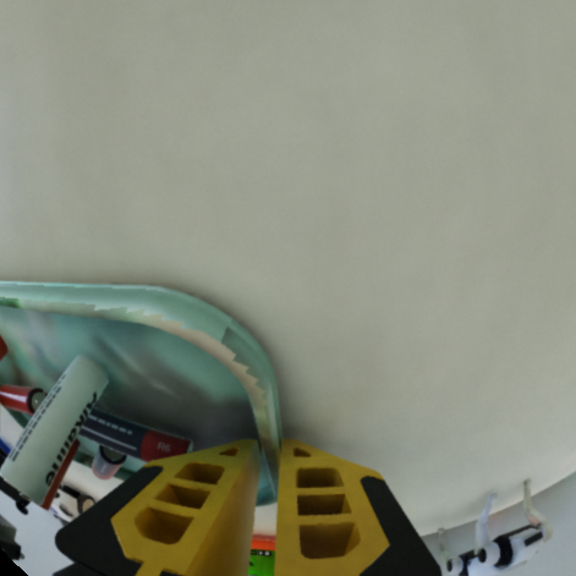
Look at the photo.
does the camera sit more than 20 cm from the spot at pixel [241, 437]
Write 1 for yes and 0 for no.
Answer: 0
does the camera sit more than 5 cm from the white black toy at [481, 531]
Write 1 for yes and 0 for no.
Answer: 1
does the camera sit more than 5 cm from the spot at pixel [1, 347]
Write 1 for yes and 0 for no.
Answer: 1
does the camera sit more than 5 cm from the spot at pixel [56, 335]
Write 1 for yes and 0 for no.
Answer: 1
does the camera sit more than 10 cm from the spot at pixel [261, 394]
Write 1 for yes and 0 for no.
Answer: 0
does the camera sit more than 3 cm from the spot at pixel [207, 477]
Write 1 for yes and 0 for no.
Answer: 1
